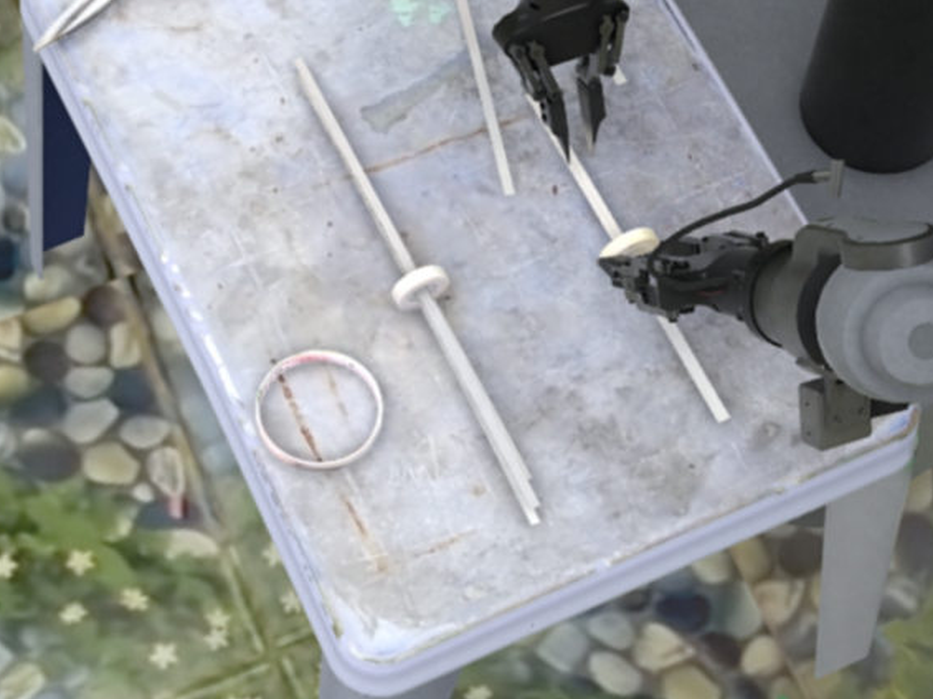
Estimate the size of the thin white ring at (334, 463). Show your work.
Actual span: about 9.0 cm
Opposite edges: (255, 411), (383, 411)
Span in pixels = 383 - 255 = 128 px
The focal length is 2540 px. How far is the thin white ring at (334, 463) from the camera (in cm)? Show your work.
Depth = focal length * actual span / span in pixels = 2540 * 9.0 / 128 = 178.6 cm
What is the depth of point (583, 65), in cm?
177.8
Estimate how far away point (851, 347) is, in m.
1.505
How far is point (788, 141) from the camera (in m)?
2.126
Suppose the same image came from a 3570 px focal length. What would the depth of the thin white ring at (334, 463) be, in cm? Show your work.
Depth = focal length * actual span / span in pixels = 3570 * 9.0 / 128 = 251.0 cm
